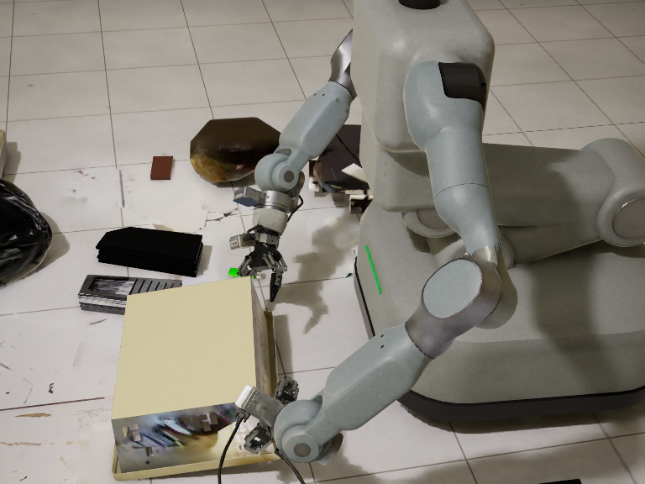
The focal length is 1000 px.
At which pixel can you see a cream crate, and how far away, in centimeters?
(170, 382), 187.2 centimeters

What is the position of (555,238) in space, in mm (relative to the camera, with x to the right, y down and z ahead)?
(463, -8, 1987)

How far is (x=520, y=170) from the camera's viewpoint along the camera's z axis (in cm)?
192.5

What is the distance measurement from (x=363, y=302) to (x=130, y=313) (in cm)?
50.0

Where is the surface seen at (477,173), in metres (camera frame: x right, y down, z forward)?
(0.233, -0.103, 1.505)

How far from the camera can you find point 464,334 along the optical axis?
1864 mm

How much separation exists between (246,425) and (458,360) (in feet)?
1.353

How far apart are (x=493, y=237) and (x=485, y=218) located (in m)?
0.032

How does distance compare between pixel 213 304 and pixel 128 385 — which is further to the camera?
pixel 213 304

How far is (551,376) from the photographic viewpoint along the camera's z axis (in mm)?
1921

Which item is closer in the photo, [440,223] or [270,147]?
[440,223]

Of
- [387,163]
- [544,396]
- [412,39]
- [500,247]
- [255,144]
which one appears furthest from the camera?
[255,144]

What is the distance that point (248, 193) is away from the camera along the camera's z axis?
83.09 inches

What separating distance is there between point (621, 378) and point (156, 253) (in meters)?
1.086

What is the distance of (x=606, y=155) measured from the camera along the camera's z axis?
2025mm

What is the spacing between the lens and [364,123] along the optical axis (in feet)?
6.299

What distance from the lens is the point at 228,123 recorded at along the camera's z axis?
9.025ft

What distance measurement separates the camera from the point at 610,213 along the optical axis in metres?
1.955
